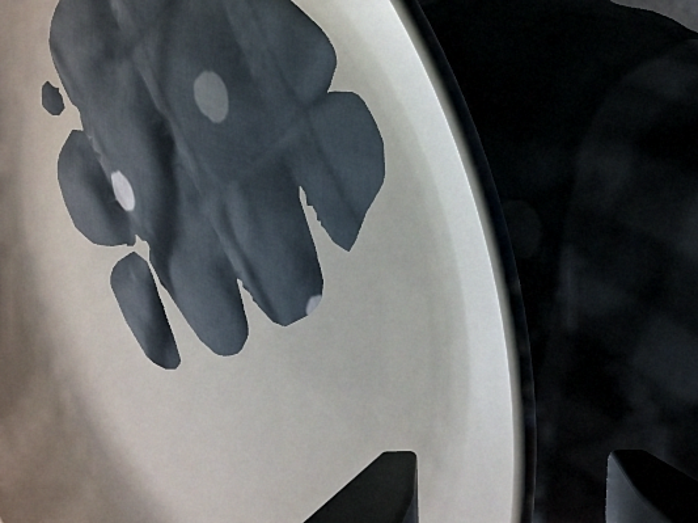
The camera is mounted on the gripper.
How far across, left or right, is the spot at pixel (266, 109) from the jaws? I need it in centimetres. left 4.0
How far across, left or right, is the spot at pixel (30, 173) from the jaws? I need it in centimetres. left 11.2
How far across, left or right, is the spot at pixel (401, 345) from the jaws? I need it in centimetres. left 1.5
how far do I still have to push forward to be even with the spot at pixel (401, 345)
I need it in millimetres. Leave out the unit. 51
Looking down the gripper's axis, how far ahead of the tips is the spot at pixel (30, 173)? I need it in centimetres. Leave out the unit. 12.8
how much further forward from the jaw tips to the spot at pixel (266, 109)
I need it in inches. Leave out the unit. 2.7
